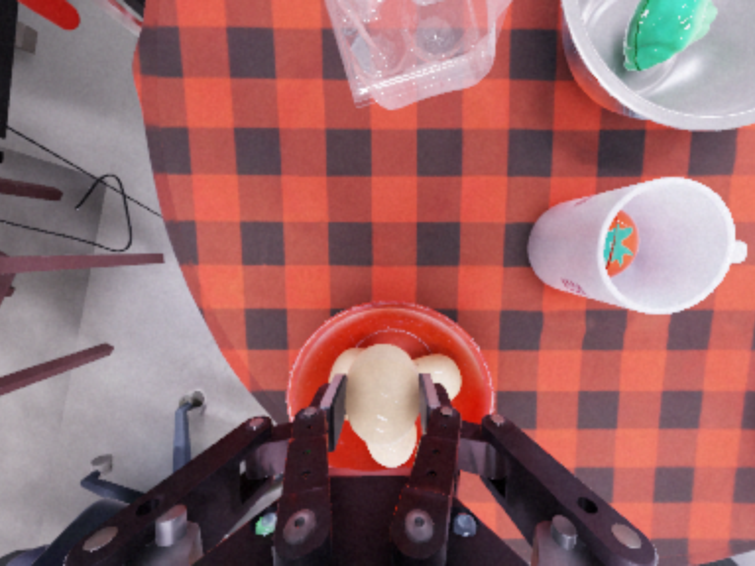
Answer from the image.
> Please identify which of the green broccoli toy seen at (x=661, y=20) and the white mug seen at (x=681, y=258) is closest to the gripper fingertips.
white mug
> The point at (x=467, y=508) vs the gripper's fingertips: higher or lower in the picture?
lower
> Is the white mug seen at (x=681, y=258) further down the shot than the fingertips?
no
